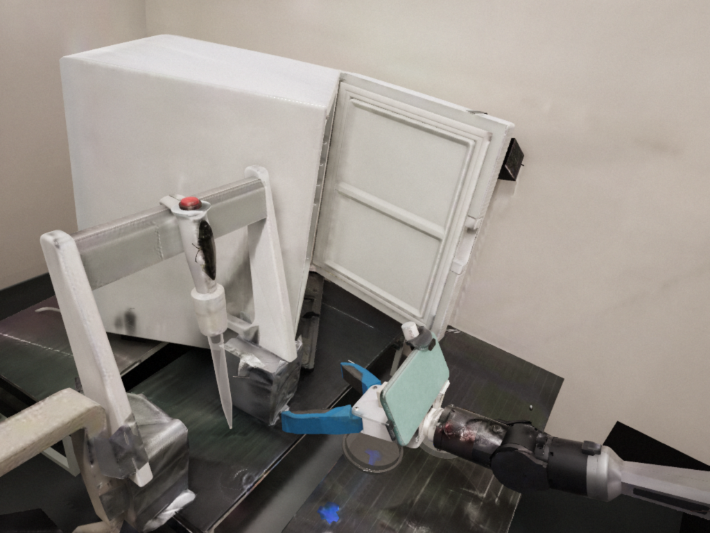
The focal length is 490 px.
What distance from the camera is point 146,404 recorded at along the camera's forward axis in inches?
24.52

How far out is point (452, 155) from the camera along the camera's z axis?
32.26 inches

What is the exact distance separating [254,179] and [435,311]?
18.18 inches

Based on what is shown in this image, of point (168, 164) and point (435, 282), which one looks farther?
point (435, 282)

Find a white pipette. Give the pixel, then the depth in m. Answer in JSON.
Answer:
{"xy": [201, 259], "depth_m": 0.523}

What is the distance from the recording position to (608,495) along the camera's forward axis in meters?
0.52

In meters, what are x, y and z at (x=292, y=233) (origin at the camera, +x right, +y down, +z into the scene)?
(-0.092, -0.048, 0.719)

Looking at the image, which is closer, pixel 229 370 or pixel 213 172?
pixel 213 172

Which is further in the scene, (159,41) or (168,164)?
(159,41)

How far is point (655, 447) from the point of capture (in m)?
0.94

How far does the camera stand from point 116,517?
57.6cm

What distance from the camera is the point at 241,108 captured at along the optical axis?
24.94 inches

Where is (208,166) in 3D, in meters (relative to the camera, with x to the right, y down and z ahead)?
(-0.201, -0.137, 0.673)

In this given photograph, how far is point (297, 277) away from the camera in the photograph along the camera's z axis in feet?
2.48

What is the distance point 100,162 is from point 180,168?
0.366 feet

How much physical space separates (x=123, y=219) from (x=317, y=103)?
287mm

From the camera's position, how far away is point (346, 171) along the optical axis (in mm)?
968

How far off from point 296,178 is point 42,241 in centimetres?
33.3
